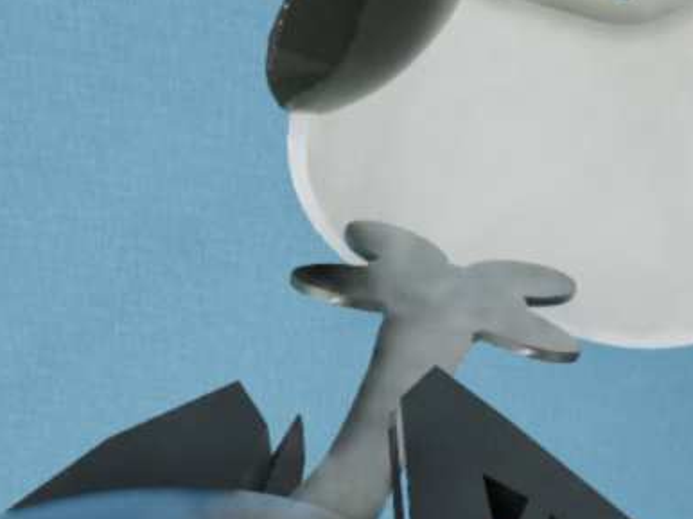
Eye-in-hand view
How far away from the viewer does pixel (546, 15) sit? Round it.
Answer:
about 29cm
Would you say pixel (243, 358) is behind pixel (666, 85), depth-wise, from the camera's view?
Answer:
yep
If I'm looking through this camera, how far away is pixel (0, 290)? Round it.
Answer:
about 36cm
Report the point-to-point distance between pixel (243, 358) and pixel (534, 85). Round it.
Answer:
about 13cm
Identify whichever of pixel (277, 27) and pixel (534, 85) lies farther from the camera.
Answer:
pixel (534, 85)
Judging from the image, how far is pixel (546, 15) from pixel (666, 85)? Round it.
Answer:
about 4cm
Is pixel (155, 385) more distant from the camera than 64cm?
Answer:
nope
How far do you reckon pixel (0, 290) is from pixel (155, 385)? Round it.
Answer:
about 5cm
